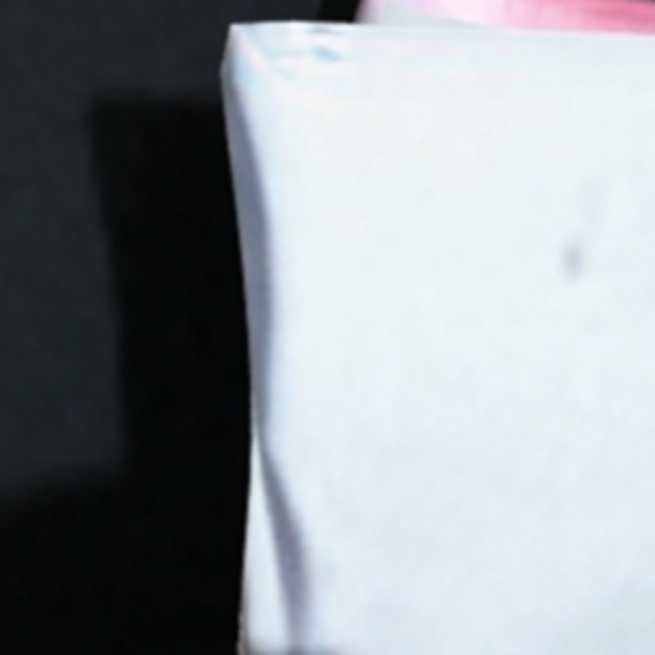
Prompt: What's the camera's distance to the surface at [50, 413] (m)? Return JSON.
Response: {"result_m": 0.199}

Prompt: Along the viewing direction, how far away is the folded garment at pixel [556, 635] (m)? Return JSON.
Response: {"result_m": 0.134}

Prompt: Now find how far the folded garment at pixel [556, 635] is from the surface at [114, 642]. [m] Return JSON.
Response: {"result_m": 0.114}

Prompt: What distance is the surface at [531, 239] from the camera at (m)? Return JSON.
Response: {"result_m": 0.111}

Prompt: Along the camera's depth axis, how much farther is the surface at [114, 642] than the surface at [245, 44] (m)? Return JSON.
Response: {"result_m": 0.115}

Prompt: Range to the surface at [363, 134] (m)? Return JSON.
Response: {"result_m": 0.102}

Prompt: Estimate depth: the surface at [293, 318]. [m] Return JSON.
Response: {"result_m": 0.107}

Prompt: How far is the surface at [245, 44] located from the surface at [585, 565] (m)? Return JSON.
Response: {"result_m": 0.074}

